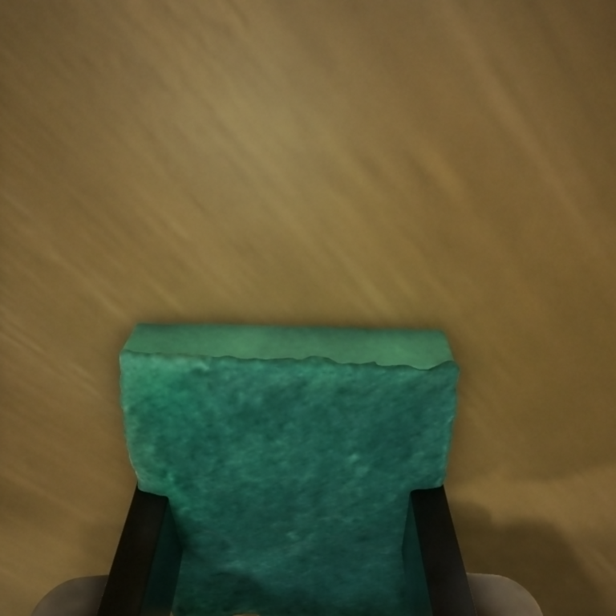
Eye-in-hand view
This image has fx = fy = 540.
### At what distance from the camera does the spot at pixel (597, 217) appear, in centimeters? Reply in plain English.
The range from the camera to the spot at pixel (597, 217) is 9.2 centimeters.

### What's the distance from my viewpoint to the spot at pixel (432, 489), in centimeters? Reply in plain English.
The range from the camera to the spot at pixel (432, 489) is 10.8 centimeters.

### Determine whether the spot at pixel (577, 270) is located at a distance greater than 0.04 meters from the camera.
yes

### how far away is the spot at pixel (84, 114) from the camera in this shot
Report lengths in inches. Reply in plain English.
The spot at pixel (84, 114) has a depth from the camera of 3.2 inches.

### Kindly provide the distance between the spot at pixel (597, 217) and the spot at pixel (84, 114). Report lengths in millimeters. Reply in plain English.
Measured in 3D, the distance from the spot at pixel (597, 217) to the spot at pixel (84, 114) is 85 millimeters.

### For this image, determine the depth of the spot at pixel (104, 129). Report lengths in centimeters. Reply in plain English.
The camera sees the spot at pixel (104, 129) at a depth of 8.3 centimeters.

